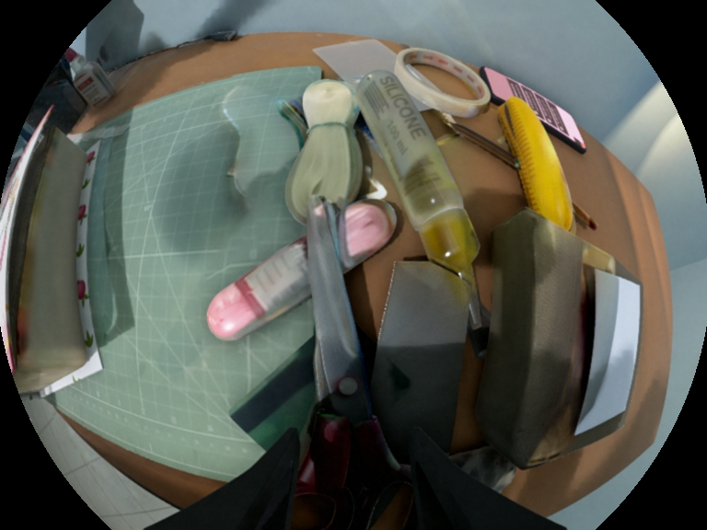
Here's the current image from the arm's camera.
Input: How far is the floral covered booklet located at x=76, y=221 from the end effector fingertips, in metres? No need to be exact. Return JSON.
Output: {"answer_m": 0.26}
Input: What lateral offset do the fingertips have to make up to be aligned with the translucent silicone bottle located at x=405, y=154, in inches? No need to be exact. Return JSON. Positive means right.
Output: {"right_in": 1}
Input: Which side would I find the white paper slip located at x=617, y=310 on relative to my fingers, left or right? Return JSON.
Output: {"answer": "right"}
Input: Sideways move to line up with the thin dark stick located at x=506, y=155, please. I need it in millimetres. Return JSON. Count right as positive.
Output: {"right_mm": 112}
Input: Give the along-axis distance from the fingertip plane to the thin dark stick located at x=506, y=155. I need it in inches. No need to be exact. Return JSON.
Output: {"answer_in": 4}
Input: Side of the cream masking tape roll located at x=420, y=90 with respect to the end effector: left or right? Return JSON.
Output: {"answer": "right"}
